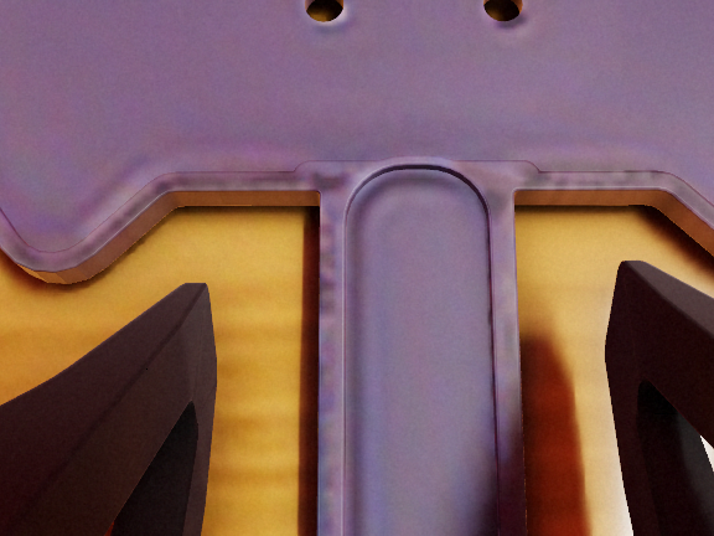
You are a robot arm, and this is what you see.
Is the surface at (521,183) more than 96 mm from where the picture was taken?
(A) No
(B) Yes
(B) Yes
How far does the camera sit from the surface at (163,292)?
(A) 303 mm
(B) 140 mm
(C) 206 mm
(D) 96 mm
(B) 140 mm
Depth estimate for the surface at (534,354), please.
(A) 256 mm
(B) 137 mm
(B) 137 mm
